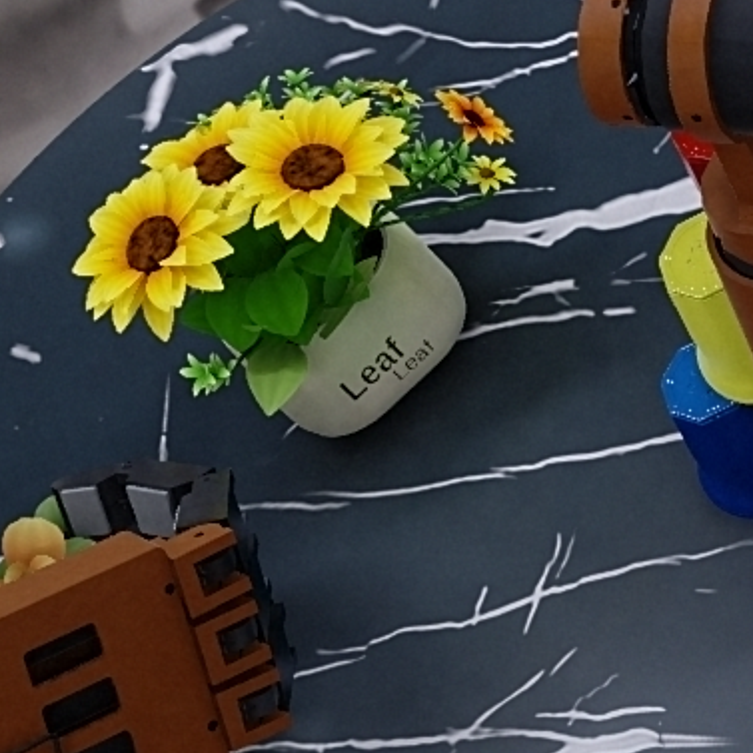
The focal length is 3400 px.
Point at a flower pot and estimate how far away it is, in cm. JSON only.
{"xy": [362, 286], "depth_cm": 171.9}
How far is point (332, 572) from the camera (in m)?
1.751
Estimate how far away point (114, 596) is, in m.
1.560
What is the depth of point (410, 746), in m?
1.681
